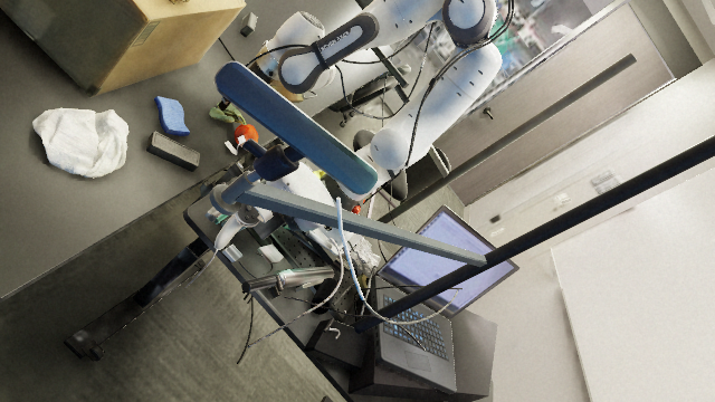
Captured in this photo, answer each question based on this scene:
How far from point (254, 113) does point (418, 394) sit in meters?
1.031

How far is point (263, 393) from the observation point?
69.01 inches

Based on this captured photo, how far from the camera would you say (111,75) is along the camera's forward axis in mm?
937

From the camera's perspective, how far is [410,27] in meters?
0.916

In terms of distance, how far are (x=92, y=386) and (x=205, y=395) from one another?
39.5cm

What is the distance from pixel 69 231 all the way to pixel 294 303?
0.501 meters

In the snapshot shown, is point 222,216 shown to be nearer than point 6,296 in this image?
No

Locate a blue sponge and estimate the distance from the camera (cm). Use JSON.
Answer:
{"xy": [167, 113], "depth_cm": 110.5}

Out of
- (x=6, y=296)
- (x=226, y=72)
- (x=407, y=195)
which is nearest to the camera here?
(x=226, y=72)

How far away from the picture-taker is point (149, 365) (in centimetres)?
146.4

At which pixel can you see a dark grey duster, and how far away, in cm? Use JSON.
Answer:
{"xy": [165, 144], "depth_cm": 102.3}

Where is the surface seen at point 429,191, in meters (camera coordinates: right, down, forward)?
(0.237, -0.031, 1.363)

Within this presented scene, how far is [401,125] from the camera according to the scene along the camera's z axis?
0.938 m

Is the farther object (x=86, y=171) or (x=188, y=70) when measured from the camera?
(x=188, y=70)

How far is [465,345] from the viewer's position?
1402 mm

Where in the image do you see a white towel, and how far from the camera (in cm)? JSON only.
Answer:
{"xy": [88, 145], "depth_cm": 84.8}

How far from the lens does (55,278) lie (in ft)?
4.541

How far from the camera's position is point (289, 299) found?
3.376 ft

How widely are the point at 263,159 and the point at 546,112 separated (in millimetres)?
1001

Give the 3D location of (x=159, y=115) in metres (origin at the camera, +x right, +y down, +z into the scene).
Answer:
(-0.525, -0.226, 1.099)
